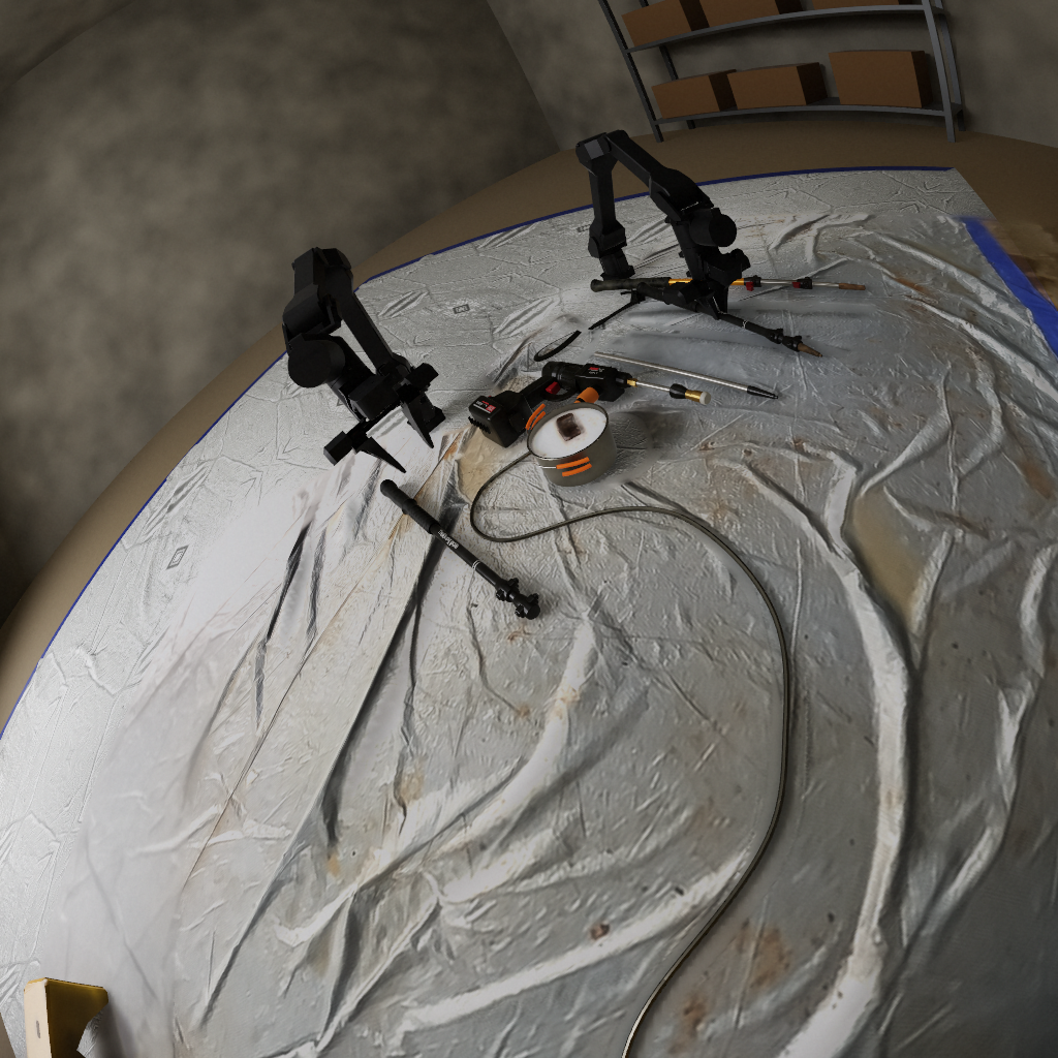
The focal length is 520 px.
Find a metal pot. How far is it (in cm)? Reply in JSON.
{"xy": [569, 455], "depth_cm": 69.7}
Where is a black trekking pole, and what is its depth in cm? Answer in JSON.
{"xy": [418, 515], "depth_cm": 82.0}
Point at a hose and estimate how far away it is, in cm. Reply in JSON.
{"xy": [727, 901], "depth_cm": 33.3}
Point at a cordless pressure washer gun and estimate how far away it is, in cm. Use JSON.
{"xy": [498, 418], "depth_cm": 84.4}
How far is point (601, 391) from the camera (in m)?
0.838
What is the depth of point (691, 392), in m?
0.731
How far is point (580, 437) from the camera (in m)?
0.726
